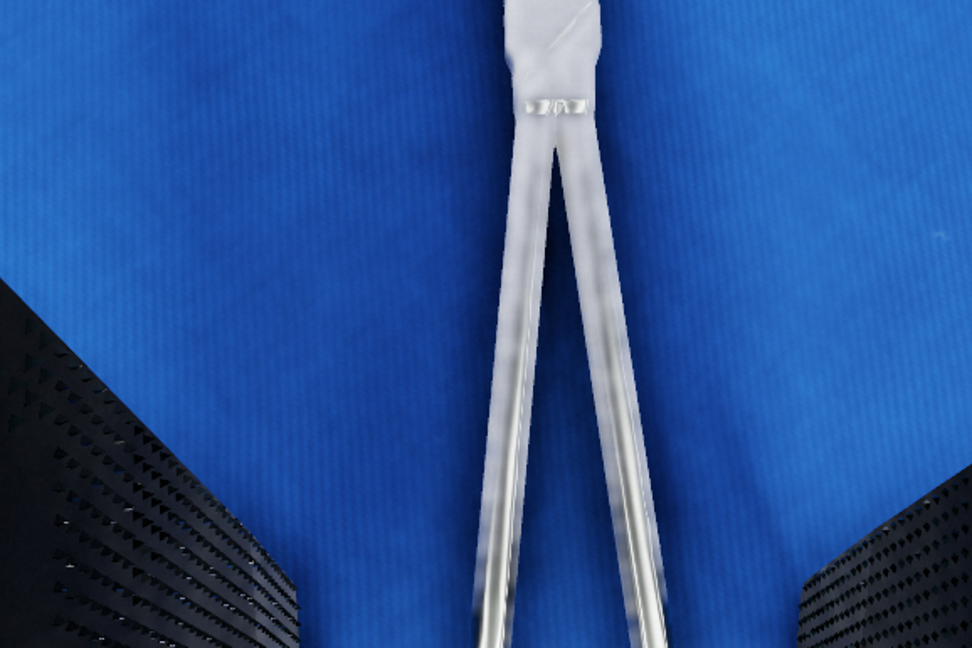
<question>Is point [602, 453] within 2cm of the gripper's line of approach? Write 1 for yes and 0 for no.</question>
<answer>1</answer>
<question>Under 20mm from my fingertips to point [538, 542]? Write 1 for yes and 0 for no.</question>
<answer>1</answer>
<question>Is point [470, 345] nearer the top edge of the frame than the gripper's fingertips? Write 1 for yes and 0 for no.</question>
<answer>1</answer>
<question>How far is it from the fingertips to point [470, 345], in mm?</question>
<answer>21mm</answer>
